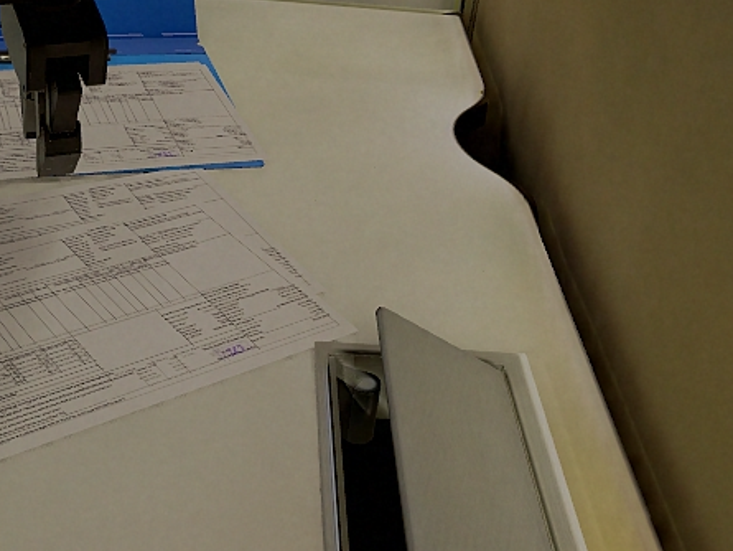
Input: Which has the lower depth value, the white printed form seen at (x=175, y=291) or pixel (x=499, y=144)?
Output: The white printed form seen at (x=175, y=291)
Input: Q: distance between the white printed form seen at (x=175, y=291) and pixel (x=147, y=42)? Use centimetres. No need to be exact.
Output: About 47 centimetres
Input: Which is further into the scene, pixel (x=147, y=42) or pixel (x=712, y=103)?
Output: Pixel (x=147, y=42)
Input: Find the real distance, not the image one, between pixel (x=498, y=372) and pixel (x=496, y=406). Use centimetres. No need to be exact.
Output: About 4 centimetres
